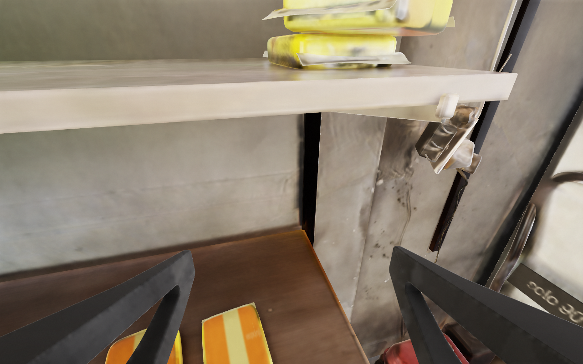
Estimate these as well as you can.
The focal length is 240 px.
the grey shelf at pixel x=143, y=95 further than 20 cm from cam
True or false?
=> False.
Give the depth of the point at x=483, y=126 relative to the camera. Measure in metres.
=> 0.565
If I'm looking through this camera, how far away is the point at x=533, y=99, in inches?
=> 22.9
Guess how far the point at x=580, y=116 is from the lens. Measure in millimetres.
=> 593
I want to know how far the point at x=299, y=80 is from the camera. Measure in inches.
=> 4.4
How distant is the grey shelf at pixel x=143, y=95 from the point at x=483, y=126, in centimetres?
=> 69.5
